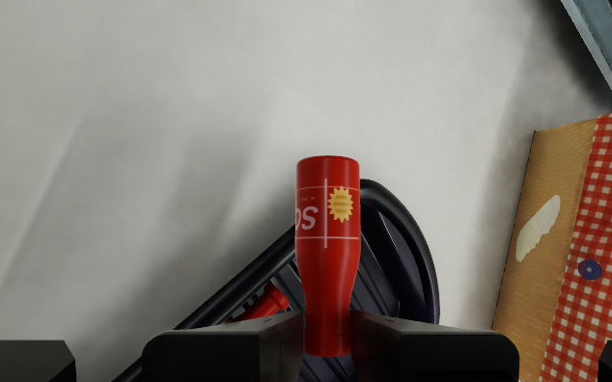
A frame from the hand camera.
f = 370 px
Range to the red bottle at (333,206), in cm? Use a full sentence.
The red bottle at (333,206) appears at a camera distance of 14.9 centimetres.

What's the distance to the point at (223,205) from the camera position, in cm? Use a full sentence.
Relative to the camera, the point at (223,205) sits at a depth of 20.0 centimetres.

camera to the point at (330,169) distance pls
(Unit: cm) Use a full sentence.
In this image, the depth of the point at (330,169) is roughly 15.1 centimetres.

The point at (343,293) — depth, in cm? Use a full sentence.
The estimated depth of the point at (343,293) from the camera is 15.1 centimetres.

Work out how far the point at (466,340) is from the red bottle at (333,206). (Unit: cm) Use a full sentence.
The actual distance between the point at (466,340) and the red bottle at (333,206) is close to 7.3 centimetres.

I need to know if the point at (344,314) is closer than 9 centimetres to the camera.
no

